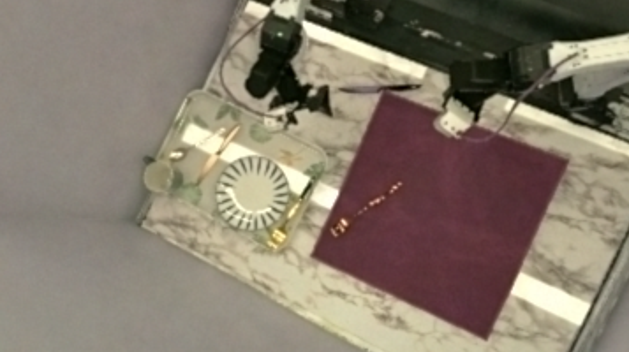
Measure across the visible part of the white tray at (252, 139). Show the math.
Actual size ≈ 45.2 cm
Opposite edges: (167, 135), (308, 205)
Size in the image = sqrt((308 - 167)^2 + (205 - 135)^2) = 157 px
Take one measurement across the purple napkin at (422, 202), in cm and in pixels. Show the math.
Actual size ≈ 47.4 cm
Opposite edges: (349, 170), (528, 250)
Size in the image = sqrt((528 - 349)^2 + (250 - 170)^2) = 196 px
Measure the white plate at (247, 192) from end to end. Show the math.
Actual size ≈ 20.4 cm
Opposite edges: (252, 154), (252, 230)
Size in the image = 230 - 154 = 76 px
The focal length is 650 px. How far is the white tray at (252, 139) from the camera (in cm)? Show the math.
Depth = focal length * actual size / size in the image = 650 * 45.2 / 157 = 187.1 cm
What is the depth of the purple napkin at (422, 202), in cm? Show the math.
Depth = focal length * actual size / size in the image = 650 * 47.4 / 196 = 157.2 cm
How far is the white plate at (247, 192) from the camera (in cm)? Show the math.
Depth = focal length * actual size / size in the image = 650 * 20.4 / 76 = 174.5 cm
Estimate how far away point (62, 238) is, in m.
1.365
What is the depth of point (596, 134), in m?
1.537
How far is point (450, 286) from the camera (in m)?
1.600
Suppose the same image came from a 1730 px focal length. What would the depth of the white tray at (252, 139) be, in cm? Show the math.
Depth = focal length * actual size / size in the image = 1730 * 45.2 / 157 = 498.1 cm
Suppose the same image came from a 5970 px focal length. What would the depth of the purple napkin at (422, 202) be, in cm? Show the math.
Depth = focal length * actual size / size in the image = 5970 * 47.4 / 196 = 1443.8 cm
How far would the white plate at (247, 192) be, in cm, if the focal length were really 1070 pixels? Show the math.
Depth = focal length * actual size / size in the image = 1070 * 20.4 / 76 = 287.2 cm
